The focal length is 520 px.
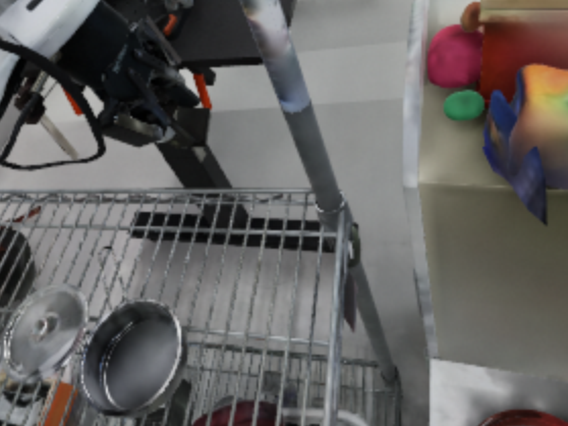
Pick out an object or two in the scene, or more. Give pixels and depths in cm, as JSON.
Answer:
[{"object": "steel saucepan", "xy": [135, 384], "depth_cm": 50.6}]

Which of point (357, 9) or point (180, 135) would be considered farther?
point (357, 9)

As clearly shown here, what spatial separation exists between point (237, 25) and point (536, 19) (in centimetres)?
44.6

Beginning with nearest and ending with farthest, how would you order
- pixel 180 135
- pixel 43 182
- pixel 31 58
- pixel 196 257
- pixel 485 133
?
pixel 31 58
pixel 485 133
pixel 180 135
pixel 196 257
pixel 43 182

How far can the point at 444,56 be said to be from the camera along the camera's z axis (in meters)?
0.426

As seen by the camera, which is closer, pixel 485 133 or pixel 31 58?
pixel 31 58

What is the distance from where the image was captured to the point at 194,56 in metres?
0.674

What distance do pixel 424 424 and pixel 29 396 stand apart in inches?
28.62

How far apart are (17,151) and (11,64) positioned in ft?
5.252

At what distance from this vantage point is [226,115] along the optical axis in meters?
1.673

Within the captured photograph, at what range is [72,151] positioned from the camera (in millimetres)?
927

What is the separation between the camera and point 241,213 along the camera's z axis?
126.0 centimetres

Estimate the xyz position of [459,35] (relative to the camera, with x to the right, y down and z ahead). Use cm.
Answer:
(14.9, -15.4, 43.4)

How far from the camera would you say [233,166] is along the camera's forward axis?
1.558 m

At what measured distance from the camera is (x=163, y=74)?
1.638ft

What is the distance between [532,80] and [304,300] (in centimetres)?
101.5

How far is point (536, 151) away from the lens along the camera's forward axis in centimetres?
33.0

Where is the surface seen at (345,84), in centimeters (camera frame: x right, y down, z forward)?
(19.0, -41.6, 161.6)
